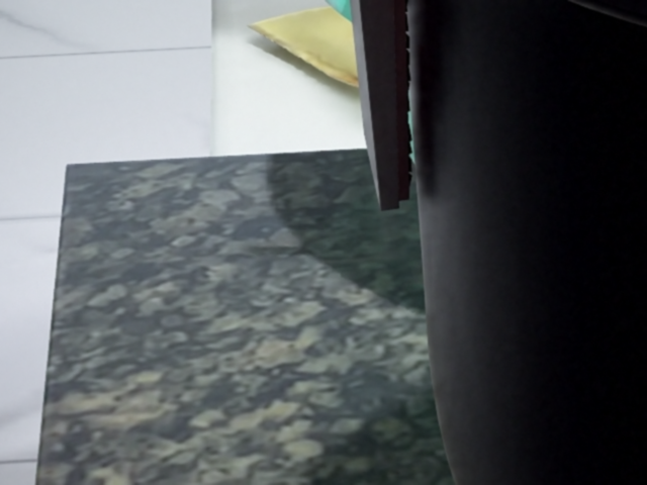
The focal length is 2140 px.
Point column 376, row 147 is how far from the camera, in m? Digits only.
0.385
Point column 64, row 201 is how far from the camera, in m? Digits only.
0.745
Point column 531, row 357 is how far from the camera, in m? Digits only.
0.366
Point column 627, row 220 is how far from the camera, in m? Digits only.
0.334
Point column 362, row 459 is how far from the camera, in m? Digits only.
0.581
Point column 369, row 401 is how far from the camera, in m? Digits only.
0.610
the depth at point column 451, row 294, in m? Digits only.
0.388
